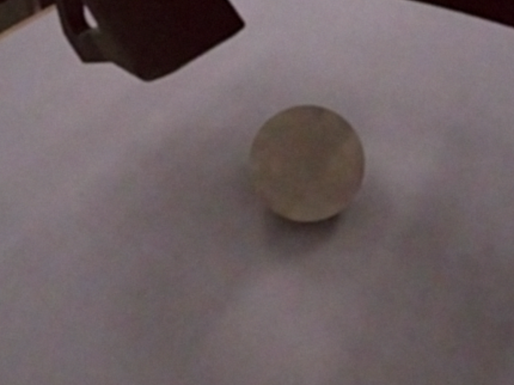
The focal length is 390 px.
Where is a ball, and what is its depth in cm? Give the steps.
Position in the image: (328, 157)
Opposite edges: (248, 163), (364, 163)
Apparent size = 364 − 248 = 116 px
Real size ≈ 3.8 cm
Depth = focal length × real size / apparent size = 390 × 3.8 / 116 = 12.8 cm
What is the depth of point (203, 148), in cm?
17.4
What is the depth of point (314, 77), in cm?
21.7
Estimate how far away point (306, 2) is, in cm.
30.7
